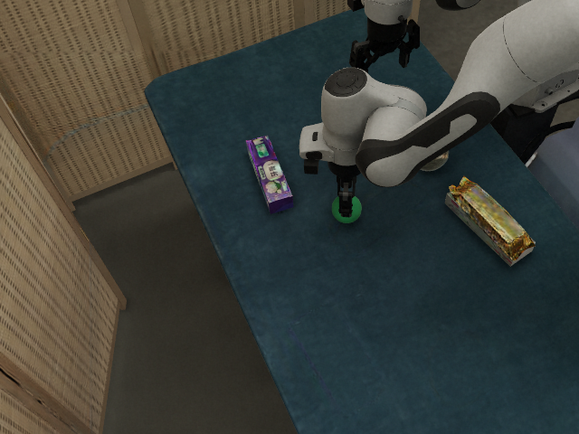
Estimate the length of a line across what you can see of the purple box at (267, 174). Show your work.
Actual size ≈ 5.7 cm
Edges: (257, 178), (281, 169)
Size in the image = sqrt((281 - 257)^2 + (178 - 169)^2) = 26 px
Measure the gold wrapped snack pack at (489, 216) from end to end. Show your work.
Actual size ≈ 19.2 cm
Edges: (459, 184), (523, 251)
Size in the image = sqrt((523 - 459)^2 + (251 - 184)^2) = 93 px
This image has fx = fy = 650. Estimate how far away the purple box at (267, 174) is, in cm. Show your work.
Depth = focal length * actual size / size in the image = 650 * 5.7 / 26 = 142.5 cm
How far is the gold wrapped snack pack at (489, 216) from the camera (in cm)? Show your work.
Depth = focal length * actual size / size in the image = 650 * 19.2 / 93 = 134.2 cm
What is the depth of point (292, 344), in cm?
127.1
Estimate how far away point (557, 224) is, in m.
1.383
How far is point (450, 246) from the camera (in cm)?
137.0
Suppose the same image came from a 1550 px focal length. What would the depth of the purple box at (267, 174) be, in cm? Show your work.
Depth = focal length * actual size / size in the image = 1550 * 5.7 / 26 = 339.8 cm
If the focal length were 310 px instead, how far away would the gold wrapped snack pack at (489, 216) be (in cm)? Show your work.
Depth = focal length * actual size / size in the image = 310 * 19.2 / 93 = 64.0 cm
